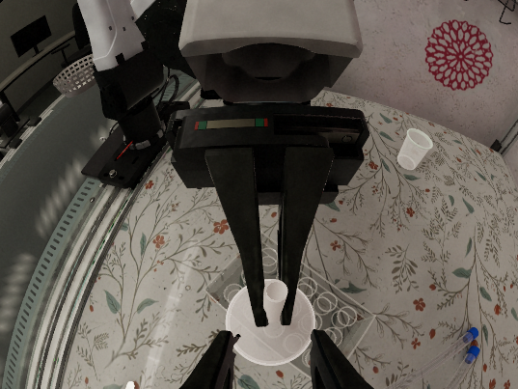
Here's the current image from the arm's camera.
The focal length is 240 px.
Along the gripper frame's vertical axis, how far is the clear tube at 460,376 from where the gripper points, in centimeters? down: 15.2 cm
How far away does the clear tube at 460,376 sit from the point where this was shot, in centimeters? 16.9 cm
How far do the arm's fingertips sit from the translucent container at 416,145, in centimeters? 32.3 cm
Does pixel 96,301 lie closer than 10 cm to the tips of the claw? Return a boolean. false
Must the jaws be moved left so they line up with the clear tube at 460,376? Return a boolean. false
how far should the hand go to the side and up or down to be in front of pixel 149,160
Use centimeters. left: 18.3 cm, then up: 1.7 cm
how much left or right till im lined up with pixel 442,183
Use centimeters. right: 28.3 cm
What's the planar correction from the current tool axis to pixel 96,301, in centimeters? left: 20.4 cm, then down: 10.1 cm
